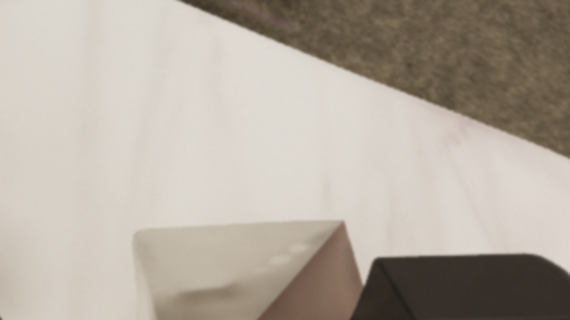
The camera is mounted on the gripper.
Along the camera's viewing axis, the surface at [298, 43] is 60.8 inches out.
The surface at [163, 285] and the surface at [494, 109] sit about 61.4 inches from each other.
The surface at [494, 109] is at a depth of 63.3 inches.
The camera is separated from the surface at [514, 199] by 18.5 inches.
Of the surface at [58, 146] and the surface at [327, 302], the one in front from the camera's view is the surface at [327, 302].
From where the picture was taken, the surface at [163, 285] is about 9.2 inches away.
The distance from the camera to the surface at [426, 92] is 61.9 inches.
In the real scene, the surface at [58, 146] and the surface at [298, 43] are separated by 49.4 inches, point to point.
